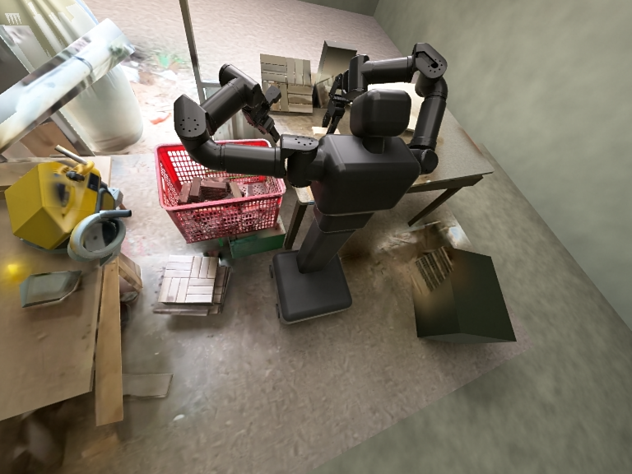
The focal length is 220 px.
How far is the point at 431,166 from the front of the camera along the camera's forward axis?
31.03 inches

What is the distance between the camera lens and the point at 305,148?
61.9cm

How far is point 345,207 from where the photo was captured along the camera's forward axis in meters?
0.769

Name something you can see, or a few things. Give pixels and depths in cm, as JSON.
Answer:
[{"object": "red crate", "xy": [161, 155], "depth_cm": 121.6}, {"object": "dark box", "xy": [453, 307], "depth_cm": 145.8}]

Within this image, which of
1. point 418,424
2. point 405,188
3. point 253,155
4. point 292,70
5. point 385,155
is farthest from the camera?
point 418,424

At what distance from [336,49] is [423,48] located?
1.897 ft

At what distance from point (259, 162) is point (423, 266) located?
164.3 cm

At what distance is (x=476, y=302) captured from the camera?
1494 mm

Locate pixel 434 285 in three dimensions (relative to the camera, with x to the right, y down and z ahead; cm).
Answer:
(88.2, 35.7, 165.7)

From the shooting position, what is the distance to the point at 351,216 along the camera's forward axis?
2.877ft

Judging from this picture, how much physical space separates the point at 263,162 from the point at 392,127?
1.236ft

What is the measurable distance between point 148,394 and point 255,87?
157.2 centimetres

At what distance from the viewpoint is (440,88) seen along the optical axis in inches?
30.67

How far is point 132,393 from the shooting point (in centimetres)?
118.3

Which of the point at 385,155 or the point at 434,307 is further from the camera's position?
the point at 434,307

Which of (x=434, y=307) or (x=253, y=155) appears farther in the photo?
(x=434, y=307)

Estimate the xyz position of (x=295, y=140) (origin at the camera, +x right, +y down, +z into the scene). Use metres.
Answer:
(-0.059, -0.272, 0.629)

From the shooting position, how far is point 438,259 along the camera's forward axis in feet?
5.505
